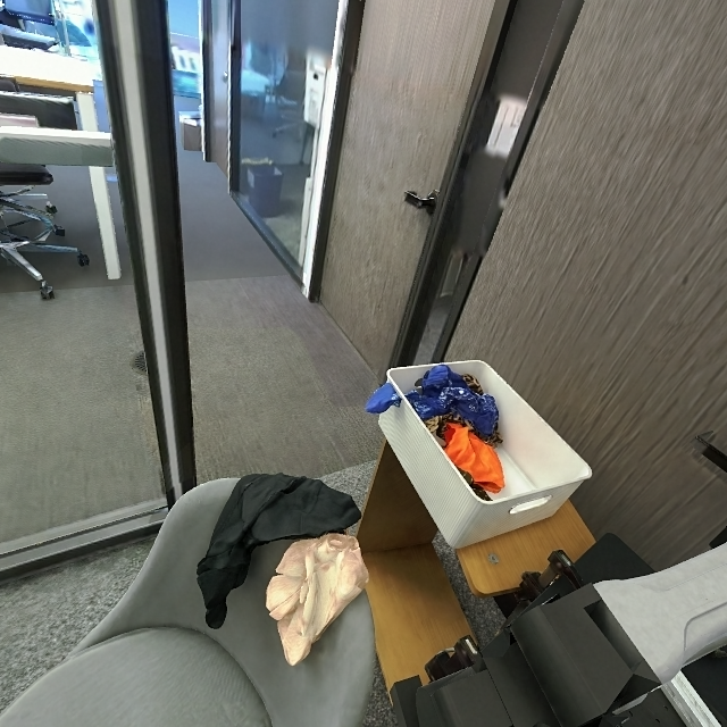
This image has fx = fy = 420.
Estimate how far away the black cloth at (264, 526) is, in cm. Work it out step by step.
Physical size ≈ 24.7 cm
Edges: (196, 578), (323, 483)
Size in pixels = √((323 - 196)² + (578 - 483)²) = 159 px
Distance from the camera = focal length · physical size / size in pixels = 420 · 24.7 / 159 = 65.2 cm
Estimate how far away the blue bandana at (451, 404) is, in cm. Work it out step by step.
Physical size ≈ 20.7 cm
Edges: (421, 383), (492, 433)
Size in pixels = √((492 - 421)² + (433 - 383)²) = 87 px
Distance from the camera = focal length · physical size / size in pixels = 420 · 20.7 / 87 = 99.9 cm
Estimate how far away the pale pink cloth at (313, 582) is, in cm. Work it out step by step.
Physical size ≈ 17.8 cm
Edges: (277, 625), (353, 536)
Size in pixels = √((353 - 277)² + (625 - 536)²) = 117 px
Distance from the camera = focal length · physical size / size in pixels = 420 · 17.8 / 117 = 63.9 cm
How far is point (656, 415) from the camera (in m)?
0.892
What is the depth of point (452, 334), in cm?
152.1
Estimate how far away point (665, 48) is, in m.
0.801
